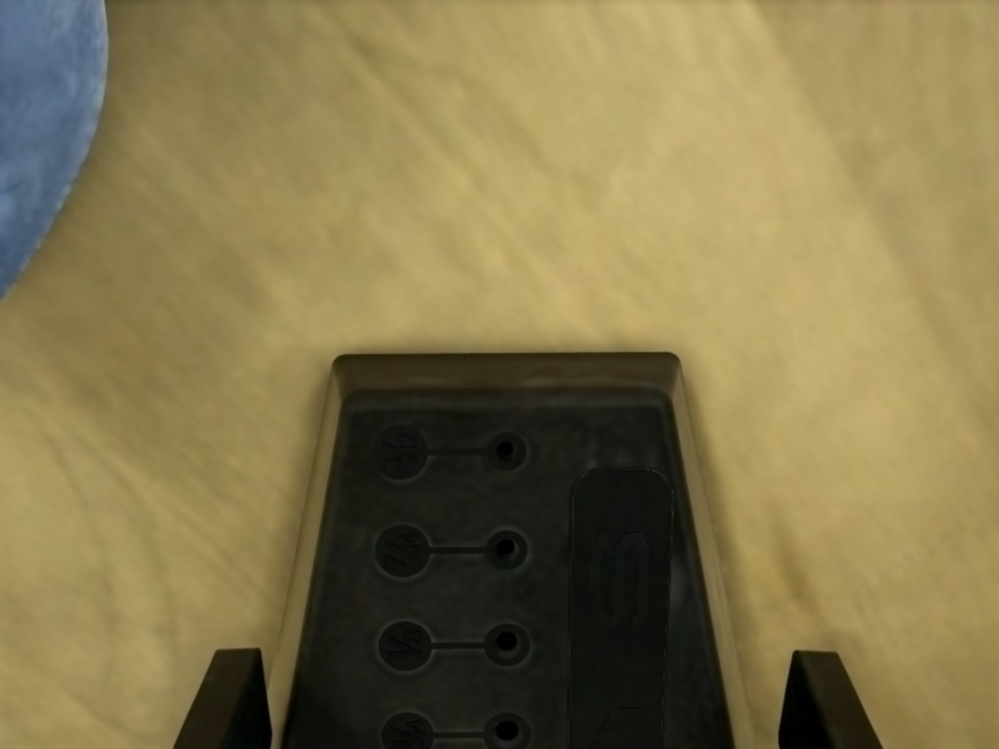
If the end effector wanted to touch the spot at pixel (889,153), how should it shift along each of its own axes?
54 millimetres right / 84 millimetres up / 10 millimetres forward

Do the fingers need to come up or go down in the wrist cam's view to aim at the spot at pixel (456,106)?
up

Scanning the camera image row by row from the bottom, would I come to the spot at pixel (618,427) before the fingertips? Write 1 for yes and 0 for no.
0

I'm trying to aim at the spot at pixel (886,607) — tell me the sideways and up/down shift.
68 millimetres right / 0 millimetres up

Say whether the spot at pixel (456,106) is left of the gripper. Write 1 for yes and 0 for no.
1

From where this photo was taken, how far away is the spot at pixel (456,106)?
127 millimetres

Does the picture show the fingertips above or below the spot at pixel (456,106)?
below

